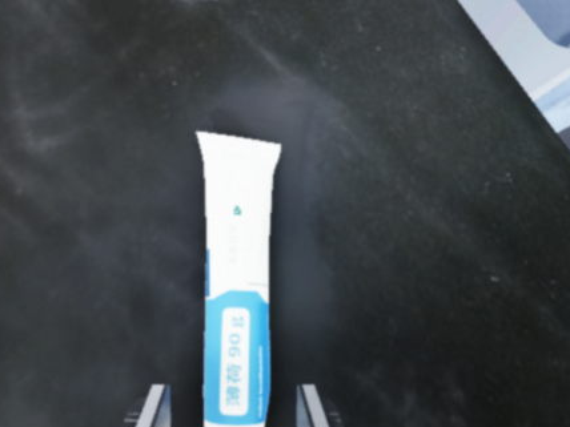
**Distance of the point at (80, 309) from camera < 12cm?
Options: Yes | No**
No

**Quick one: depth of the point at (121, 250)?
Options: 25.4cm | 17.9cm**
25.4cm

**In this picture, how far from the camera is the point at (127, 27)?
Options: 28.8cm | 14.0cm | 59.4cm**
28.8cm

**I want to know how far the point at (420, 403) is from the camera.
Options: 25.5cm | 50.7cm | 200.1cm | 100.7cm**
25.5cm

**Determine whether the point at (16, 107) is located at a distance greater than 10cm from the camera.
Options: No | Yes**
Yes

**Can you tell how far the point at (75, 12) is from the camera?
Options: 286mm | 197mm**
286mm

